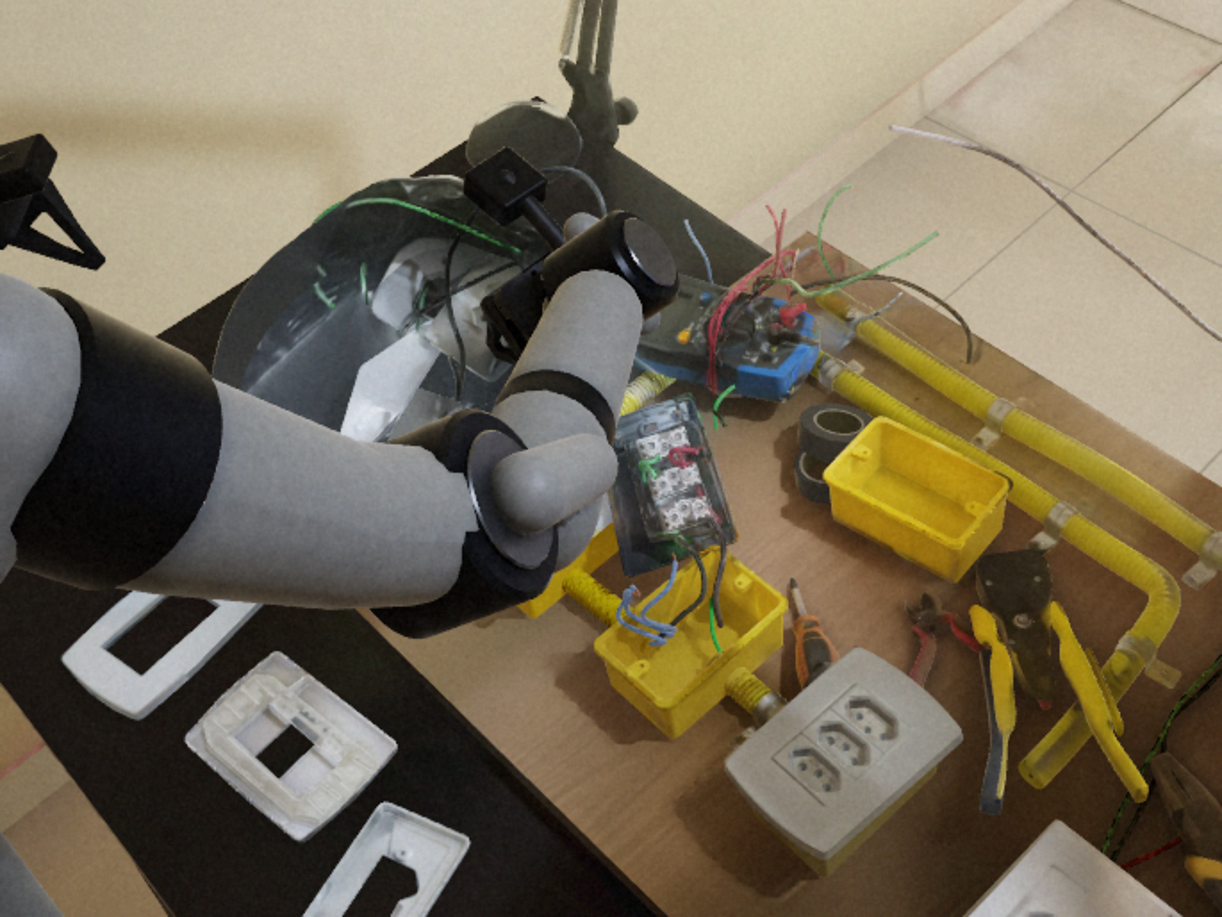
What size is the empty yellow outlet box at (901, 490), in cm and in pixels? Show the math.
Physical size ≈ 11.5 cm
Opposite edges: (836, 458), (995, 537)
Size in the image = √((995 - 836)² + (537 - 458)²) = 178 px
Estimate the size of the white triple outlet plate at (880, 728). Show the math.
Physical size ≈ 12.2 cm
Opposite edges: (765, 819), (918, 684)
Size in the image = √((918 - 765)² + (819 - 684)²) = 204 px
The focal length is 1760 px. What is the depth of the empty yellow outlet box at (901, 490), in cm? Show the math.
Distance from the camera = focal length · physical size / size in the image = 1760 · 11.5 / 178 = 113.7 cm
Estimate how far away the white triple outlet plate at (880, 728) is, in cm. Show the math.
Distance from the camera = focal length · physical size / size in the image = 1760 · 12.2 / 204 = 105.3 cm
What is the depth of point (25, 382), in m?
0.529
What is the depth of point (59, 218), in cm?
131.3
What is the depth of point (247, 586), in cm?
63.3
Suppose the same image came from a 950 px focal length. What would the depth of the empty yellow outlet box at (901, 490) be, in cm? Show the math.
Distance from the camera = focal length · physical size / size in the image = 950 · 11.5 / 178 = 61.4 cm
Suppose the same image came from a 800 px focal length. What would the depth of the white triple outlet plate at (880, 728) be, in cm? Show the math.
Distance from the camera = focal length · physical size / size in the image = 800 · 12.2 / 204 = 47.8 cm
